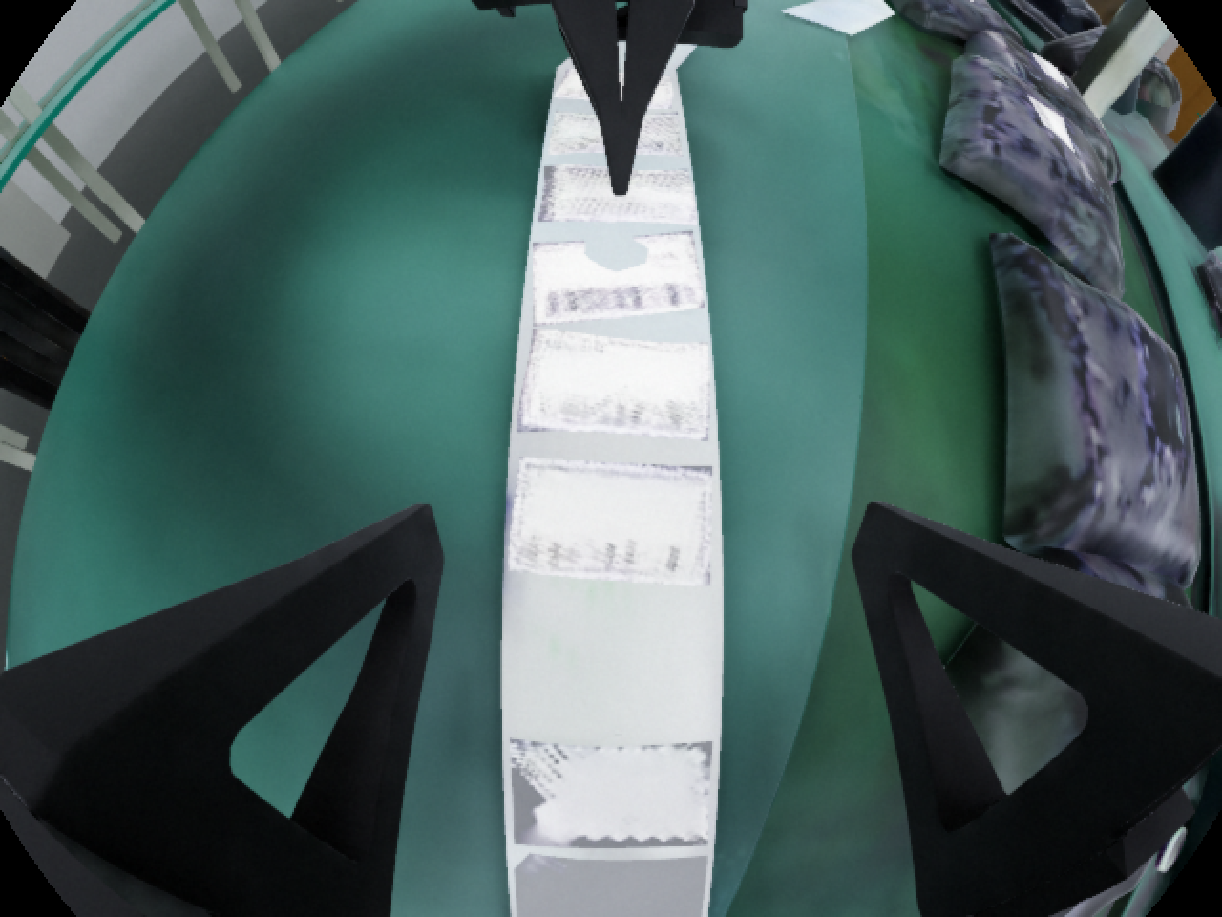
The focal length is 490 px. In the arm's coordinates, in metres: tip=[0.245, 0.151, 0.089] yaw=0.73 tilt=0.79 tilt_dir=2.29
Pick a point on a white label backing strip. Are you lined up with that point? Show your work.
White label backing strip: pixel (554, 658)
Spot straight below the gripper: (639, 551)
Offset right in the image ≈ -0.024 m
Offset up in the image ≈ -0.030 m
Image right, in the arm's axes = (cos(yaw), sin(yaw)) = (cos(0.73), sin(0.73)) = (0.745, 0.667)
Image up, in the arm's axes = (-sin(yaw), cos(yaw)) = (-0.667, 0.745)
Move = offset right · image right + offset up · image up = -0.024 · (0.745, 0.667) + (-0.030) · (-0.667, 0.745) = (0.002, -0.038) m
New position = tip + move = (0.245, 0.151) + (0.002, -0.038) = (0.247, 0.113) m
Length of the move = √(0.002² + (-0.038)²) = 0.038 m
Lined up (within 0.02 m)? 0.038 ≥ 0.02, so no
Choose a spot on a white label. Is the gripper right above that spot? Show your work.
White label: pixel (556, 537)
Spot straight below the gripper: (639, 551)
Offset right in the image ≈ -0.023 m
Offset up in the image ≈ 0.004 m
Image right, in the arm's axes = (cos(yaw), sin(yaw)) = (cos(0.73), sin(0.73)) = (0.745, 0.667)
Image up, in the arm's axes = (-sin(yaw), cos(yaw)) = (-0.667, 0.745)
Move = offset right · image right + offset up · image up = -0.023 · (0.745, 0.667) + 0.004 · (-0.667, 0.745) = (-0.020, -0.012) m
New position = tip + move = (0.245, 0.151) + (-0.020, -0.012) = (0.225, 0.139) m
Length of the move = √((-0.020)² + (-0.012)²) = 0.023 m
Lined up (within 0.02 m)? 0.023 ≥ 0.02, so no
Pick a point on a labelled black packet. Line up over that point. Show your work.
Labelled black packet: pixel (1007, 119)
Spot straight below the gripper: (639, 551)
Offset right in the image ≈ 0.246 m
Offset up in the image ≈ 0.246 m
Image right, in the arm's axes = (cos(yaw), sin(yaw)) = (cos(0.73), sin(0.73)) = (0.745, 0.667)
Image up, in the arm's axes = (-sin(yaw), cos(yaw)) = (-0.667, 0.745)
Move = offset right · image right + offset up · image up = 0.246 · (0.745, 0.667) + 0.246 · (-0.667, 0.745) = (0.019, 0.347) m
New position = tip + move = (0.245, 0.151) + (0.019, 0.347) = (0.264, 0.498) m
Length of the move = √(0.019² + 0.347²) = 0.348 m
Lined up to begin with (within 0.02 m)? 0.348 ≥ 0.02, so no
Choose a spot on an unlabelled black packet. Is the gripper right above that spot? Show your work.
Unlabelled black packet: pixel (1125, 486)
Spot straight below the gripper: (639, 551)
Offset right in the image ≈ 0.204 m
Offset up in the image ≈ 0.009 m
Image right, in the arm's axes = (cos(yaw), sin(yaw)) = (cos(0.73), sin(0.73)) = (0.745, 0.667)
Image up, in the arm's axes = (-sin(yaw), cos(yaw)) = (-0.667, 0.745)
Move = offset right · image right + offset up · image up = 0.204 · (0.745, 0.667) + 0.009 · (-0.667, 0.745) = (0.146, 0.143) m
New position = tip + move = (0.245, 0.151) + (0.146, 0.143) = (0.391, 0.294) m
Length of the move = √(0.146² + 0.143²) = 0.204 m
Lined up (within 0.02 m)? 0.204 ≥ 0.02, so no
